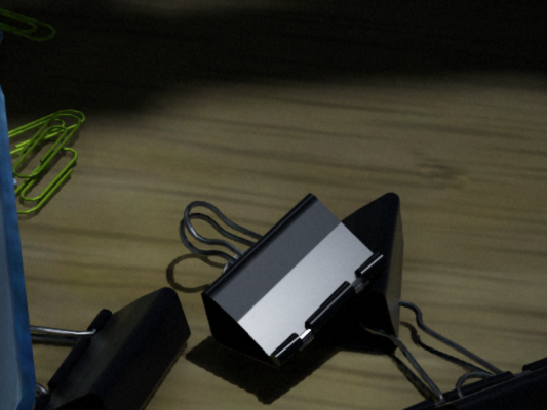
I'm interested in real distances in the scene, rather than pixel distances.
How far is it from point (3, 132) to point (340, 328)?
0.134 metres

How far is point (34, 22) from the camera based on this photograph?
66.7 centimetres

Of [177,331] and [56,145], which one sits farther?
[56,145]

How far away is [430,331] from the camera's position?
0.545 meters

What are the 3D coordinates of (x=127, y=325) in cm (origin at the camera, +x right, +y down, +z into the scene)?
(-3.2, 2.7, 53.5)

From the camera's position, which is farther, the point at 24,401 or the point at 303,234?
the point at 303,234

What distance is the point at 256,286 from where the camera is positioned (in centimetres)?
53.3

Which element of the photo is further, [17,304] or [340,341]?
[340,341]

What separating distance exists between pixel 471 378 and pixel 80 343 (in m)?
0.087

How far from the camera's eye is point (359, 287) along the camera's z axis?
0.537m

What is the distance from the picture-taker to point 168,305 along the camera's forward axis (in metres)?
0.539

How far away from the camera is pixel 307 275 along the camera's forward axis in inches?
21.11

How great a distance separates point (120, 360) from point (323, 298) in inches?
1.88

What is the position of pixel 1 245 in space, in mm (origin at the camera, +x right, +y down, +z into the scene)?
(-47, 7, 421)

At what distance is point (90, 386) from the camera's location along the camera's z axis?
1.685ft

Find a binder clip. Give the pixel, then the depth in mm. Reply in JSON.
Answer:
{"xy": [274, 318], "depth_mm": 530}

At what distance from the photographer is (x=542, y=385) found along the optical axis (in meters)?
0.512
